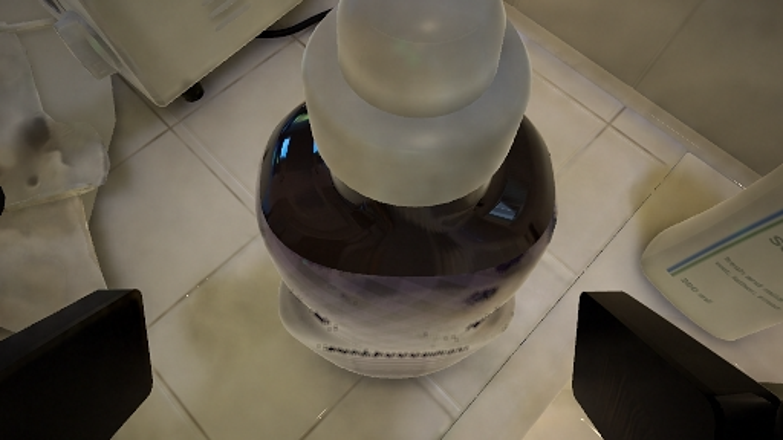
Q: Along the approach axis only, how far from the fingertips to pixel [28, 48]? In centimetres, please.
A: About 28.2 centimetres along the axis.
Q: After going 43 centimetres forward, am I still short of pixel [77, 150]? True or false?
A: false
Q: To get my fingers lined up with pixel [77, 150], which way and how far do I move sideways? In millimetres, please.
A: Approximately 196 millimetres to the left.
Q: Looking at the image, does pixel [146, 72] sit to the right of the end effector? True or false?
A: false
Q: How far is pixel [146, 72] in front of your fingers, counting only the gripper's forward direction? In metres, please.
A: Pixel [146, 72] is 0.205 metres ahead.
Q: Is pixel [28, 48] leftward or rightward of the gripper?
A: Left, as far as I can tell.
